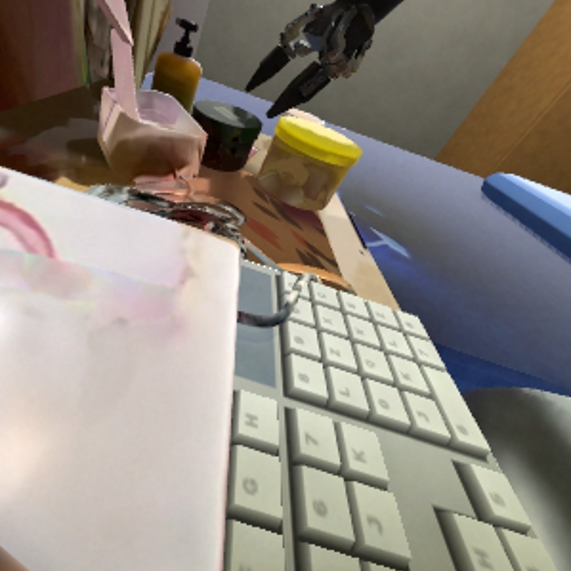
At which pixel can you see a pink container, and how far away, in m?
[149, 148], 0.211 m

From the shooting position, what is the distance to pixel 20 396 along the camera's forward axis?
7.6 centimetres

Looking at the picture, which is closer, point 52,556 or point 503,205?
point 52,556

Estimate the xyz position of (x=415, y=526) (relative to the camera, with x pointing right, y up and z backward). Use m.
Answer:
(0.037, -0.077, -0.149)

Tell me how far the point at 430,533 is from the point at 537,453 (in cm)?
22.0

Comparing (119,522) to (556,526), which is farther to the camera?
(556,526)

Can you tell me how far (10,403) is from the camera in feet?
0.243

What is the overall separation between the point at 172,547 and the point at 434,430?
128mm

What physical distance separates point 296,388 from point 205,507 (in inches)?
2.69

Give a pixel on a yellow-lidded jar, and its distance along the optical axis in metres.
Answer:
(289, 169), 0.302 metres

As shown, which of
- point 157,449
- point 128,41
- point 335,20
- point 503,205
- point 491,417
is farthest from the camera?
point 503,205

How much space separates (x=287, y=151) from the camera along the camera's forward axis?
11.60 inches

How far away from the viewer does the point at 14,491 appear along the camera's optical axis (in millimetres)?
68

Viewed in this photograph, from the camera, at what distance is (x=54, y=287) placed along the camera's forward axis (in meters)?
0.097

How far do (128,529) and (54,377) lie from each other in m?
0.041

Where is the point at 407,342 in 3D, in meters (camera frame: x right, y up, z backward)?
(0.061, -0.024, -0.216)

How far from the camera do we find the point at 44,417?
77 mm

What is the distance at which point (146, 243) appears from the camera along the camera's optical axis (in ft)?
0.434

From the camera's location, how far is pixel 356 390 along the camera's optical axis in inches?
6.62
